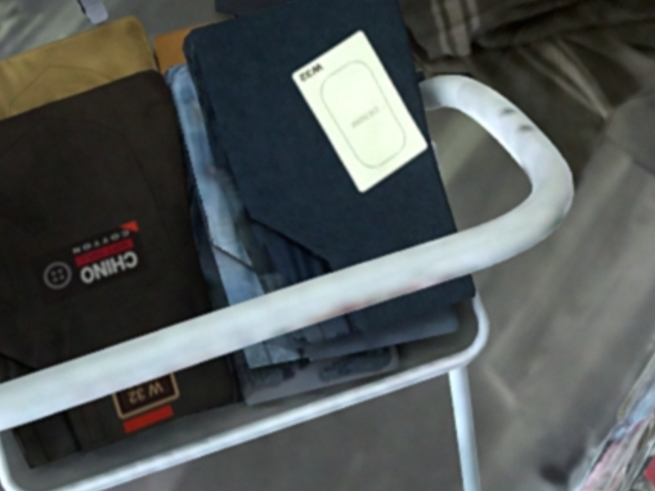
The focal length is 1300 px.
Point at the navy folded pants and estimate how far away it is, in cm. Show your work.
Position in the image: (293, 172)
Opposite edges: (215, 165), (423, 105)
Apparent size = sqrt((423 - 215)^2 + (165 - 105)^2) = 216 px
Real size ≈ 16.9 cm
Depth = focal length * real size / apparent size = 1300 * 16.9 / 216 = 101.7 cm
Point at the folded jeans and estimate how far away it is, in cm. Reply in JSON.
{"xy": [233, 273], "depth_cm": 99.9}
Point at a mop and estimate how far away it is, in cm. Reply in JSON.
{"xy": [595, 56], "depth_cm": 186.7}
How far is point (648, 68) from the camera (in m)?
1.878
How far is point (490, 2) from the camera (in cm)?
181.6
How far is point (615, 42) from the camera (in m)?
1.861
